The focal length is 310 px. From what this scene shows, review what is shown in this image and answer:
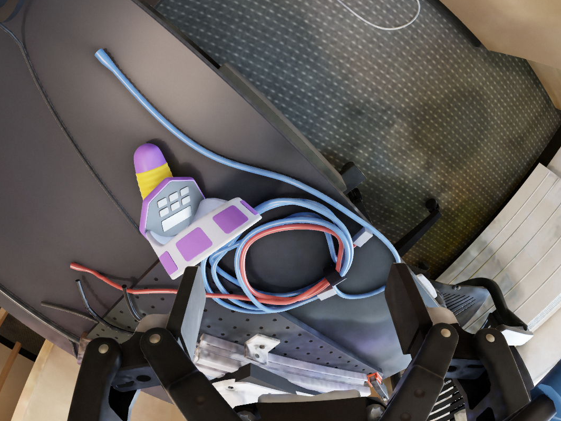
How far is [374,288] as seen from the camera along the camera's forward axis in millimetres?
378

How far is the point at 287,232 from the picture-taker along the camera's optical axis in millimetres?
323

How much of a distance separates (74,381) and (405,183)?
5.473 feet

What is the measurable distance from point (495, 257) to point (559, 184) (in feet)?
1.26

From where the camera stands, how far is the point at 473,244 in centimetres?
109.6

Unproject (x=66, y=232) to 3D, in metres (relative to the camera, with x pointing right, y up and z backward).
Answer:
(-0.263, -0.027, -0.313)

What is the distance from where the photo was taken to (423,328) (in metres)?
0.10

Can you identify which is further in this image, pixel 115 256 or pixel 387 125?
pixel 387 125

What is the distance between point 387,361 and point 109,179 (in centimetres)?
53.0

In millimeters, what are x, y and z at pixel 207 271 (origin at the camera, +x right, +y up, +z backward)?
(-82, -68, -333)

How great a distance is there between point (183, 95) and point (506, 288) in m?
1.16

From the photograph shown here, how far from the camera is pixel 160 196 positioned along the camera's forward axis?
243mm

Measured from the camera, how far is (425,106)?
2.983 feet

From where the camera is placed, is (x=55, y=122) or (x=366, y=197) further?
(x=366, y=197)

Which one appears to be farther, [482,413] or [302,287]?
[302,287]

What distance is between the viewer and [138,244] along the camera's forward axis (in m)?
0.33

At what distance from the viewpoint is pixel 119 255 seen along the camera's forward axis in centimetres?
33.3
